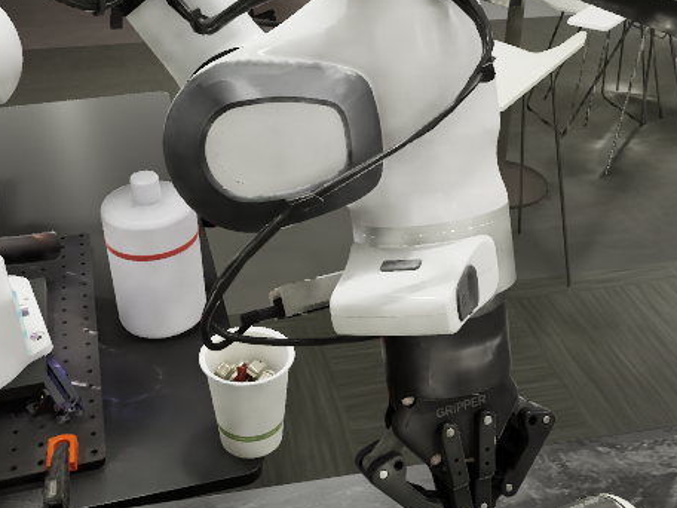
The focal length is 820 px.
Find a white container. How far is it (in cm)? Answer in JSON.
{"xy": [149, 274], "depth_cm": 94.1}
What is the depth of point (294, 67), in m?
0.403
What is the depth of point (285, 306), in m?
0.512
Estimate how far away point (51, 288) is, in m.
1.053
